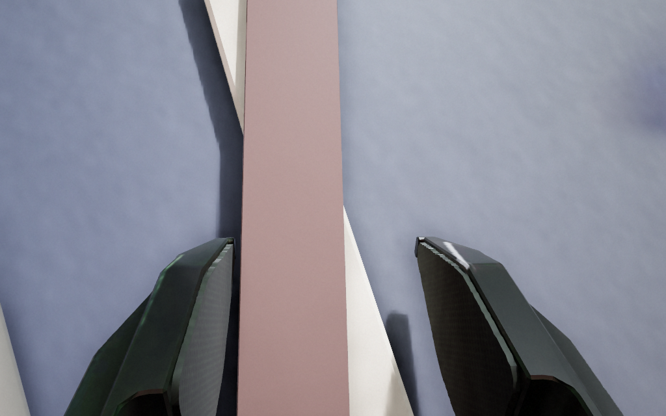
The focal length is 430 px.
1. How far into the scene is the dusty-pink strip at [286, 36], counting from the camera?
4.5 inches
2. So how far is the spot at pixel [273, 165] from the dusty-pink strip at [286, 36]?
1.5 inches
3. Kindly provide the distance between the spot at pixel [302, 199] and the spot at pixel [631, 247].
4.0 inches
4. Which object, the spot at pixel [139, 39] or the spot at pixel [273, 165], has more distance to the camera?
the spot at pixel [139, 39]
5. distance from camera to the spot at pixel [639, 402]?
4.7 inches
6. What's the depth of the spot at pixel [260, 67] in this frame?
4.4 inches
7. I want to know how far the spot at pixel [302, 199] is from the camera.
4.1 inches
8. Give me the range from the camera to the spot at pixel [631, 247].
5.1 inches
